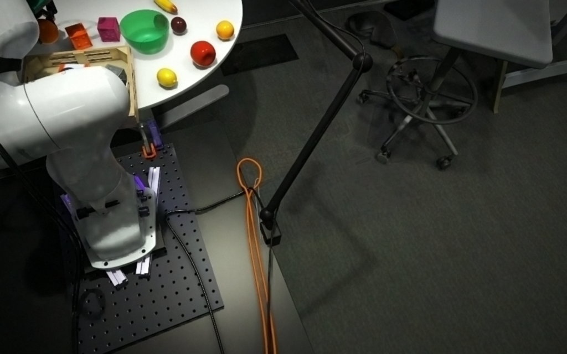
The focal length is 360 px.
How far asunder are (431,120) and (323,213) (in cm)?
67.8

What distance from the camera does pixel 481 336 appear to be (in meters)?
1.565

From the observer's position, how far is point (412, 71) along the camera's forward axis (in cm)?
215.1

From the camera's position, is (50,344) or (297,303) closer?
(50,344)

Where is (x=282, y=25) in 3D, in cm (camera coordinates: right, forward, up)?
(-0.6, 243.2, 101.0)

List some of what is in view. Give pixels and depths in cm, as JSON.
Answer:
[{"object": "red apple", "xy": [201, 55], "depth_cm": 113.8}, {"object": "swivel chair", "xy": [469, 22], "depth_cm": 141.8}, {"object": "green bowl", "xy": [146, 28], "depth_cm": 122.3}]

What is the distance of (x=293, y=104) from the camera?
2.107 m

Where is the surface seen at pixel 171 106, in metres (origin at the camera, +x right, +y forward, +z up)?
(-0.625, 2.031, 0.393)

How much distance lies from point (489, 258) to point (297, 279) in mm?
934

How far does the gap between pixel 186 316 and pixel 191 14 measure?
3.409 feet

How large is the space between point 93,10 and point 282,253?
121.1 cm

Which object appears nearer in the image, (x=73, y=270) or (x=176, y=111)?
(x=73, y=270)

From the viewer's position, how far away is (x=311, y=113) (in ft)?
6.844

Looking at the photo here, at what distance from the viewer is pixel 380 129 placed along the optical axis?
2069mm

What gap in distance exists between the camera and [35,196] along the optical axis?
19.90 inches

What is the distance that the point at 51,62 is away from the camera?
1.119m

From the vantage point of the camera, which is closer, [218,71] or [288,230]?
[288,230]

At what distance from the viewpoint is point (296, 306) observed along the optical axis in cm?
156.4
